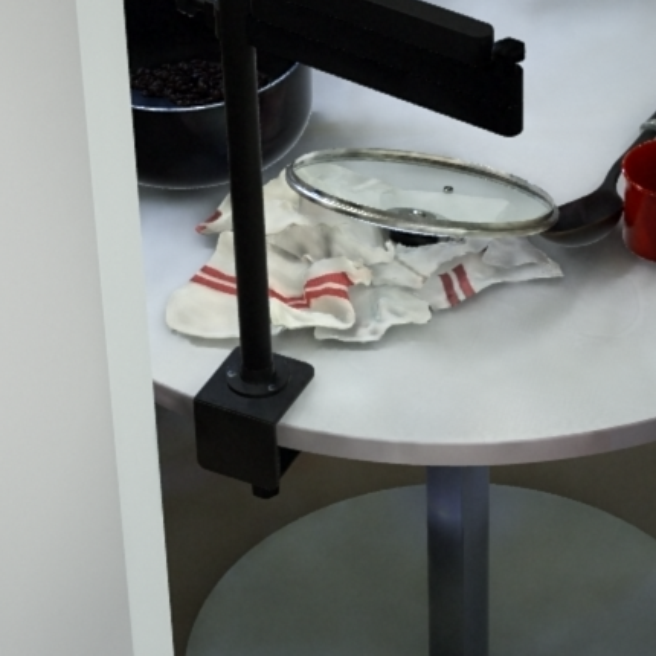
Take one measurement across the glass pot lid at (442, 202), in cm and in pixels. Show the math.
Physical size ~ 24.2 cm
Edge pixels: (288, 185), (558, 215)
Apparent size = sqrt((558 - 288)**2 + (215 - 185)**2) = 272 px
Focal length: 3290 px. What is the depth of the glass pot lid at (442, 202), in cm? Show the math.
Depth = focal length * physical size / apparent size = 3290 * 24.2 / 272 = 292.7 cm
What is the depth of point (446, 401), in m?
2.824
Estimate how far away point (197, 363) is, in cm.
288.2
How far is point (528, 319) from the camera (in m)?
2.904
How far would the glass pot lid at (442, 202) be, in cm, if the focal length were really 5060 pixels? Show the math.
Depth = focal length * physical size / apparent size = 5060 * 24.2 / 272 = 450.2 cm
